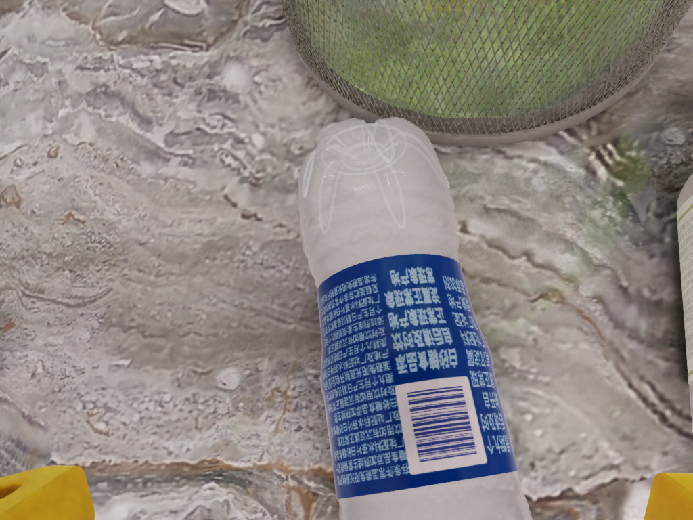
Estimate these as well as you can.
the spot at pixel 520,373 z-depth	237 mm
camera proximity the plastic bottle near 368,235 vs the mesh bin near 528,126	the plastic bottle
the spot at pixel 576,150 distance from lens	273 mm
camera range to the spot at pixel 691,471	215 mm
camera depth of the spot at pixel 132,121	314 mm
distance camera to the spot at pixel 612,451	221 mm
est. distance the plastic bottle near 368,235 to the spot at pixel 7,374	194 mm
3D dist the spot at pixel 132,121 to the mesh bin near 528,126	216 mm
